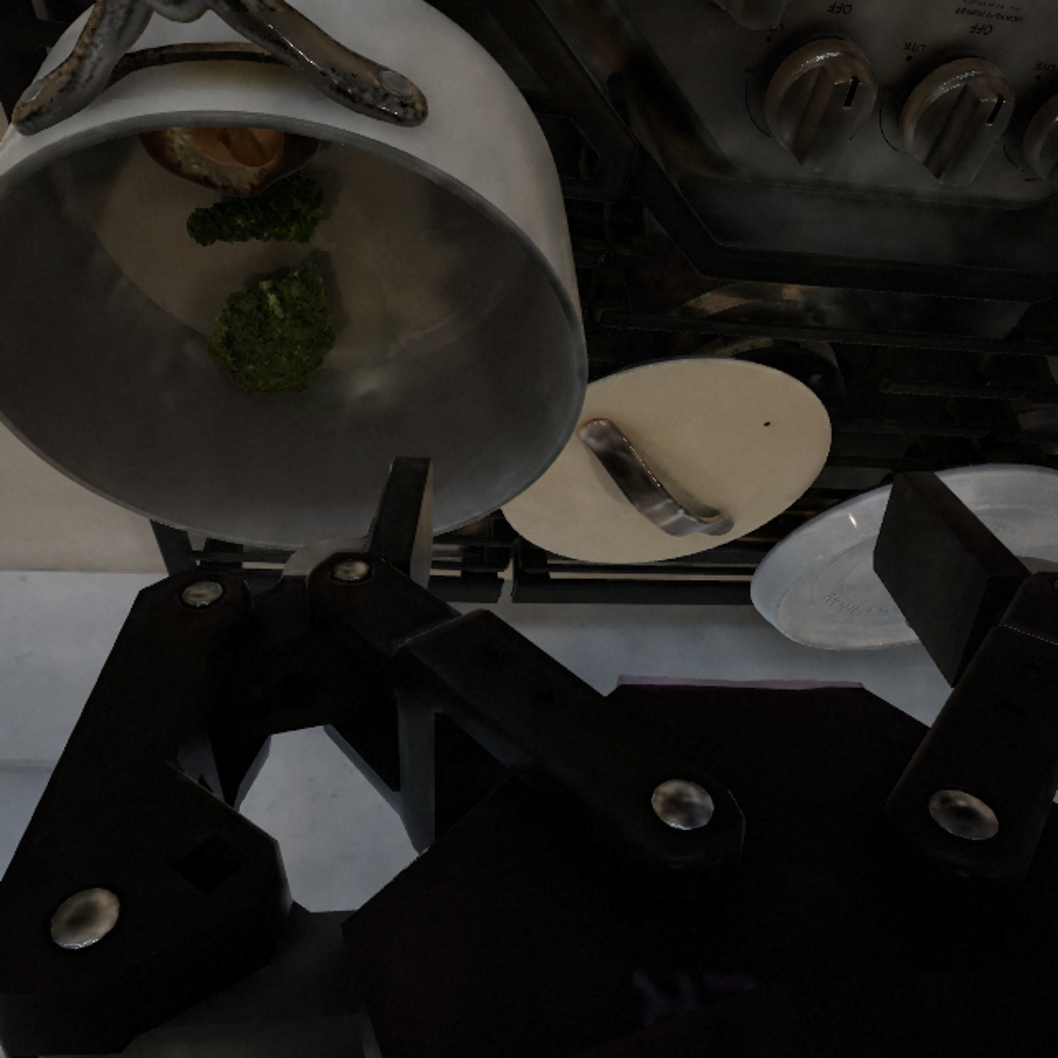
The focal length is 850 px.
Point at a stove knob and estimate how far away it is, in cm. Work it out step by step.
Pixel: (979, 108)
Edge pixels: (914, 89), (996, 141)
Apparent size = sqrt((996 - 914)^2 + (141 - 89)^2) = 97 px
Physical size ≈ 4.0 cm
Distance from the camera = focal length * physical size / apparent size = 850 * 4.0 / 97 = 35.1 cm
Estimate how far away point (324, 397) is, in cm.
40.8
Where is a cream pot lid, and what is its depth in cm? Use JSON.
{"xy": [648, 473], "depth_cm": 47.9}
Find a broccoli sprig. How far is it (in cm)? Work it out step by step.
Pixel: (280, 212)
Edge pixels: (200, 243), (327, 198)
Apparent size = sqrt((327 - 200)^2 + (243 - 198)^2) = 135 px
Physical size ≈ 4.8 cm
Distance from the camera = focal length * physical size / apparent size = 850 * 4.8 / 135 = 30.2 cm
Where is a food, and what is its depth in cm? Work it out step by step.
Pixel: (266, 354)
Edge pixels: (219, 365), (330, 313)
Apparent size = sqrt((330 - 219)^2 + (365 - 313)^2) = 123 px
Physical size ≈ 5.4 cm
Distance from the camera = focal length * physical size / apparent size = 850 * 5.4 / 123 = 37.3 cm
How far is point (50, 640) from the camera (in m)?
0.642
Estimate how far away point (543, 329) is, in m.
0.349
